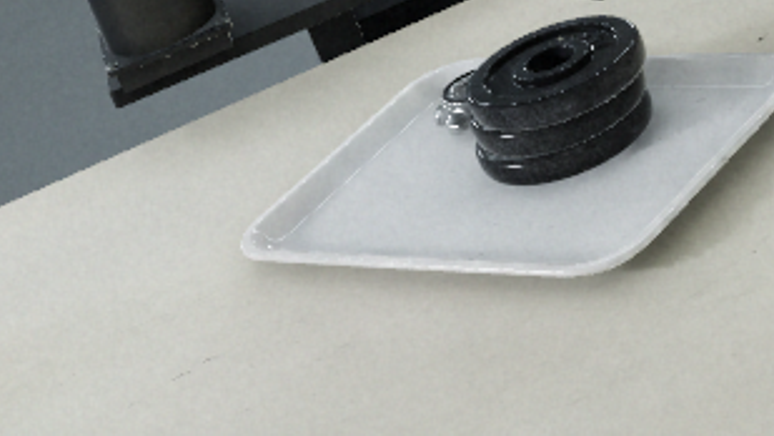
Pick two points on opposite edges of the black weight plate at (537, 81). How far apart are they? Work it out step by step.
Real span: about 9.3 cm
Edge pixels: (471, 109), (640, 37)
Apparent span = sqrt((640 - 471)^2 + (109 - 37)^2) = 184 px
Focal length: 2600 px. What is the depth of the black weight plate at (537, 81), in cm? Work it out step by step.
Depth = focal length * real span / apparent span = 2600 * 9.3 / 184 = 131.4 cm
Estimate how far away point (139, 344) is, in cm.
131.8
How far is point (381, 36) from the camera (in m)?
1.647
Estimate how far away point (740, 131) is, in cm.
124.7
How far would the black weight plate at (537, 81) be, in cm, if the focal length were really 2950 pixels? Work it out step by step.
Depth = focal length * real span / apparent span = 2950 * 9.3 / 184 = 149.1 cm
